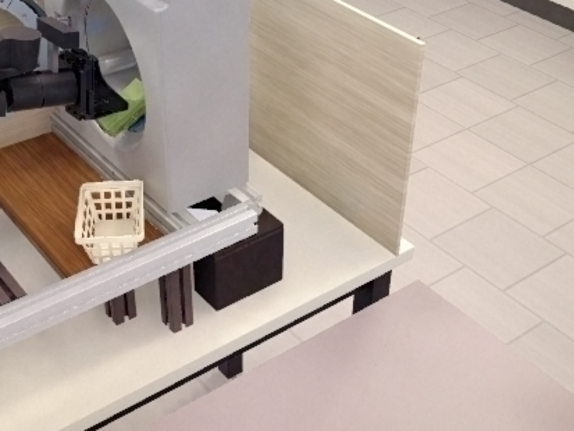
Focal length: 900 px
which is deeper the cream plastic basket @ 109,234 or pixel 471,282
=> pixel 471,282
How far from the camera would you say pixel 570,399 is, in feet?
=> about 4.4ft
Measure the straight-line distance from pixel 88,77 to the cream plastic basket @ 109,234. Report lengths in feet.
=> about 0.8ft
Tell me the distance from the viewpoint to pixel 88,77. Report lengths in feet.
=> about 4.5ft
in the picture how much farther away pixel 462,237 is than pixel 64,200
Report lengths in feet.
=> about 4.5ft
